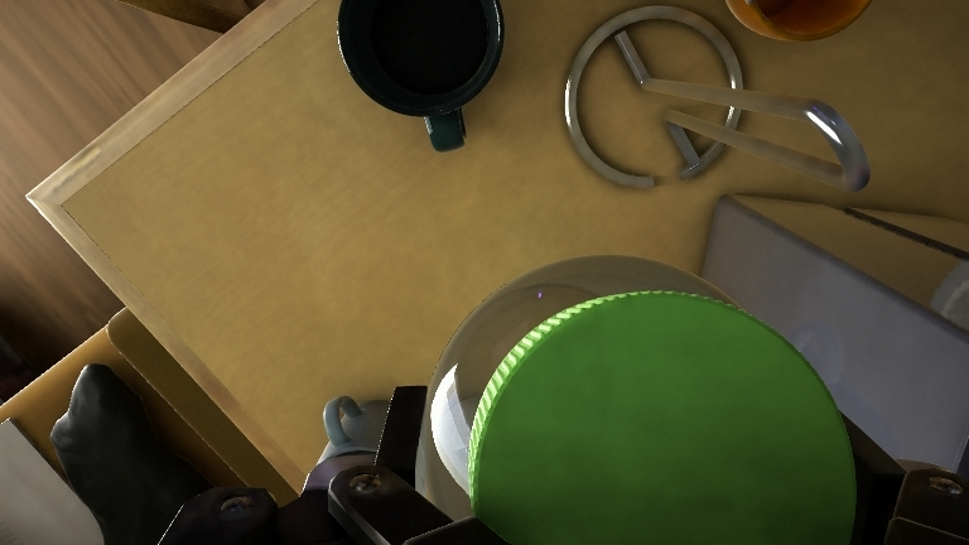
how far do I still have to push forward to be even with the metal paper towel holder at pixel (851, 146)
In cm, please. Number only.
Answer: 9.8
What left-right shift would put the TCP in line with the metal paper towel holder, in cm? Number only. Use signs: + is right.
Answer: 10.4
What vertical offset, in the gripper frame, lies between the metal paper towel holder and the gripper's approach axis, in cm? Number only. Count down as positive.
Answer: -5.2
